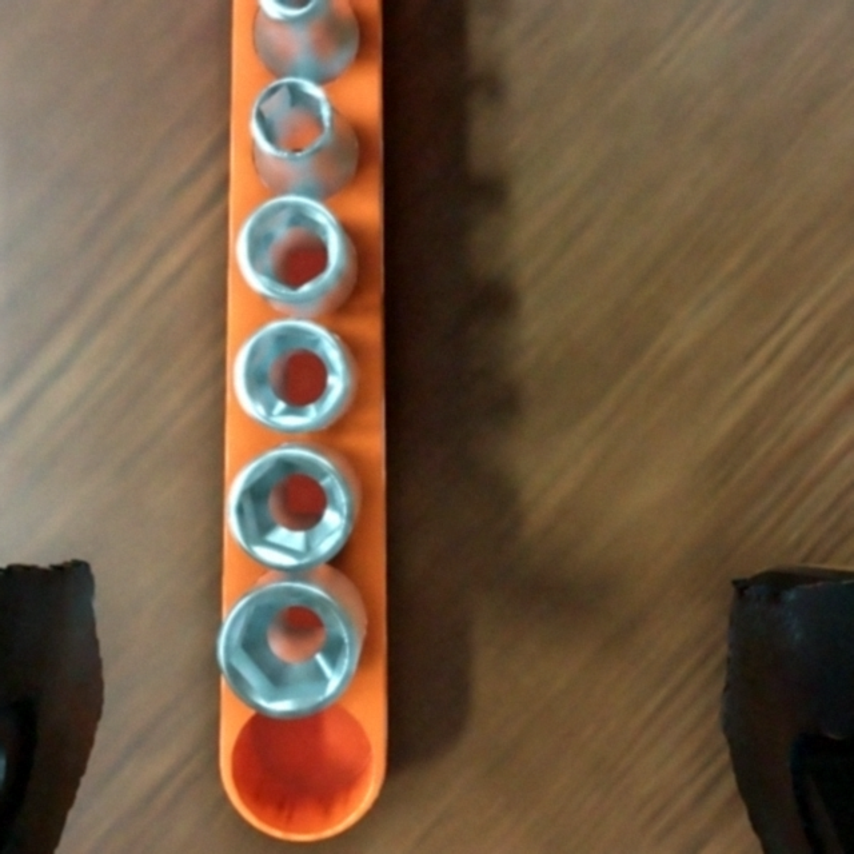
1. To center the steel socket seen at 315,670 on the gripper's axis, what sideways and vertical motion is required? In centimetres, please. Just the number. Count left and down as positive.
[+1.0, +1.0]
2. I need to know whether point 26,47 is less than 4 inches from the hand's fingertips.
yep
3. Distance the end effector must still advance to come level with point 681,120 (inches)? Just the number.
1.7
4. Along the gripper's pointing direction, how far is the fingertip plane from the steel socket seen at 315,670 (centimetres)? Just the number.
1.2
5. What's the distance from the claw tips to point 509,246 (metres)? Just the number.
0.053
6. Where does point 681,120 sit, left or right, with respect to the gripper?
right
